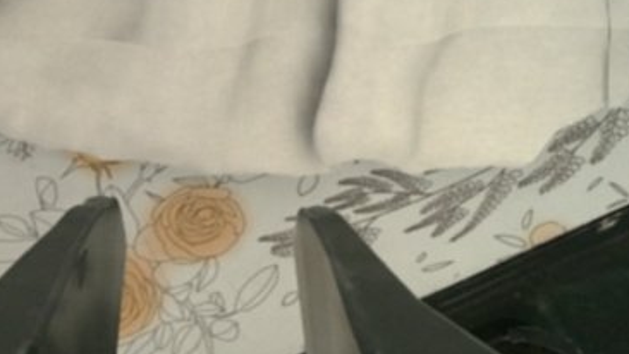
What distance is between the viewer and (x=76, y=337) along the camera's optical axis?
0.118 metres

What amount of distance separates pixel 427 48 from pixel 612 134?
0.289ft

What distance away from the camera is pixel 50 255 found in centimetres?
11.9

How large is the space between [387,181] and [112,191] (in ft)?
0.258

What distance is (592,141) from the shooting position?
1.053ft

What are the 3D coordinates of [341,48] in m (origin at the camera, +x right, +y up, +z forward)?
(0.006, 0.029, 0.252)

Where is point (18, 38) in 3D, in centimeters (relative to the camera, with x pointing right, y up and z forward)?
(-6.8, 3.2, 25.3)

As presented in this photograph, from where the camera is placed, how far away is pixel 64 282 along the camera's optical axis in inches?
4.32

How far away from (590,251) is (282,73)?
4.87 inches

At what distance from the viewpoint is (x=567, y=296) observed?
35.0 centimetres

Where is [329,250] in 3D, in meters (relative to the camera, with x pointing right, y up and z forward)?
(0.002, -0.008, 0.126)

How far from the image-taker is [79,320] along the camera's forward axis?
0.120 m

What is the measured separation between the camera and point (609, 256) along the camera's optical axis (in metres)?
0.342

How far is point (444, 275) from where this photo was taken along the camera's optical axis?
343 mm

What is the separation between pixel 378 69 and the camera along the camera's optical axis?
0.837 ft

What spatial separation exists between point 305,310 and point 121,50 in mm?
125
